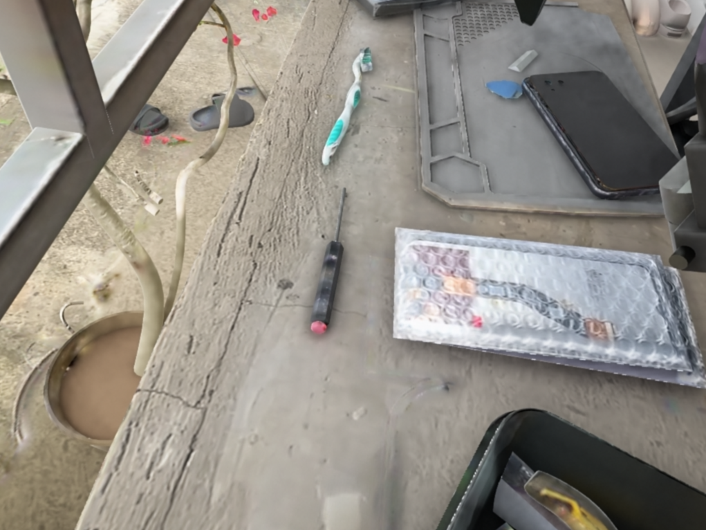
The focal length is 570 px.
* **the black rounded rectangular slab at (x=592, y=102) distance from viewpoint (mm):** 534
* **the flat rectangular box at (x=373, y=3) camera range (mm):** 634
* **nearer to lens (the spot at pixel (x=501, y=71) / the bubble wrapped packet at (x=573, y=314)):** bubble wrapped packet at (x=573, y=314)
